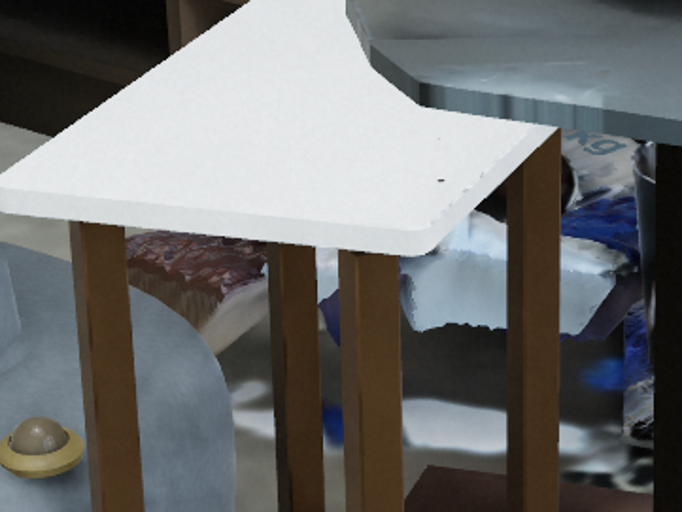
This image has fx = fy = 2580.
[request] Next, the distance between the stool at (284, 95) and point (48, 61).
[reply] 1.34 m
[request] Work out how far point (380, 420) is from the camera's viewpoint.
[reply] 1.63 m
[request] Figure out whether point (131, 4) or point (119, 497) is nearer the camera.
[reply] Point (119, 497)
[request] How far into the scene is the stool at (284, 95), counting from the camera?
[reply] 1.72 m
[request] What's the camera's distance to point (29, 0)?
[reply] 3.17 m
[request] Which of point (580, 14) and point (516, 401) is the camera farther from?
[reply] Point (516, 401)
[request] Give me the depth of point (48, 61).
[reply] 3.02 m
